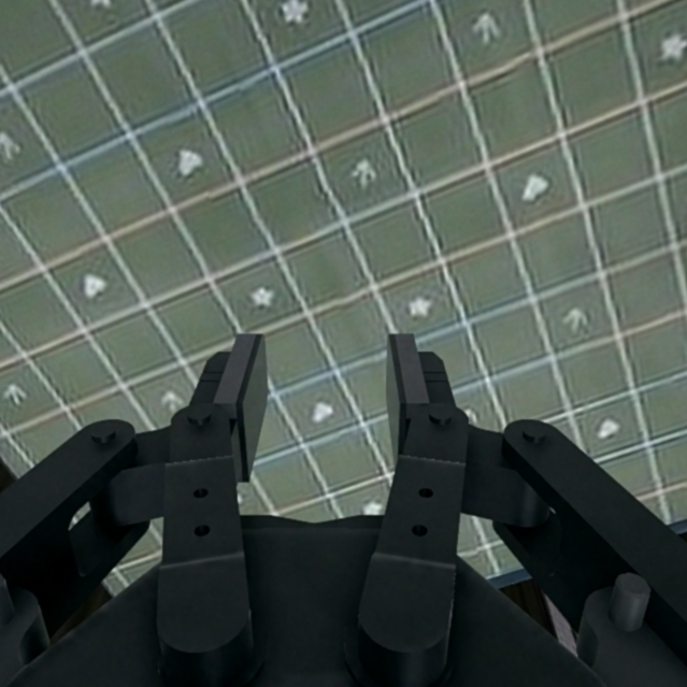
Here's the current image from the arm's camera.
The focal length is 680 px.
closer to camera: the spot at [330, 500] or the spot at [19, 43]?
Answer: spot at [19, 43]
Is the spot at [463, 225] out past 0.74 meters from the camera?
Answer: nope
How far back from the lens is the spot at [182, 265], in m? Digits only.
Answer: 0.442
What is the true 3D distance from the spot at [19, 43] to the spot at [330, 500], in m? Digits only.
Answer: 0.372
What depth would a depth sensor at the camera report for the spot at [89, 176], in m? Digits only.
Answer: 0.415
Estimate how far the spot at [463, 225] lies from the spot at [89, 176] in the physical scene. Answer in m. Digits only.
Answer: 0.234
